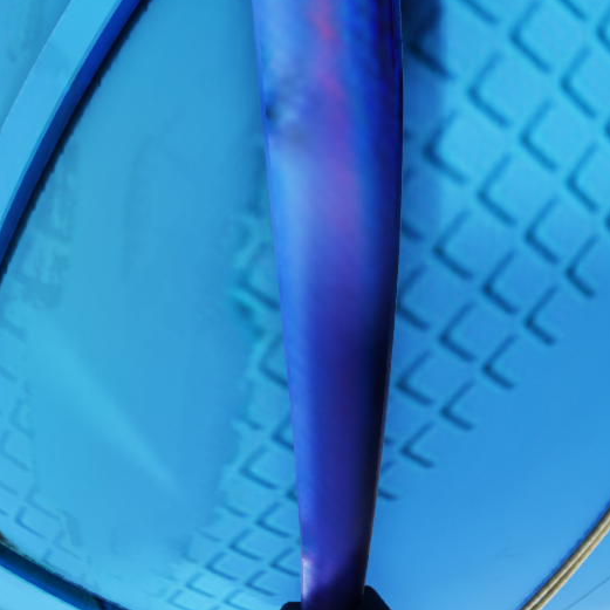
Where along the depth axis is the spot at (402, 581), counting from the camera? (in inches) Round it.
Approximately 3 in
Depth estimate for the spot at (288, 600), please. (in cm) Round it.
Approximately 8 cm
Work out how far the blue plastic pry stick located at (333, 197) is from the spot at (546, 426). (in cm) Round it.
Approximately 5 cm
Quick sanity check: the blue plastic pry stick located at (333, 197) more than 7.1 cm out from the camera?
Nope
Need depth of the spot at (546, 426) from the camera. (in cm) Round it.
Approximately 7 cm
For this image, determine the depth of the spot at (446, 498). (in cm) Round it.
Approximately 7 cm
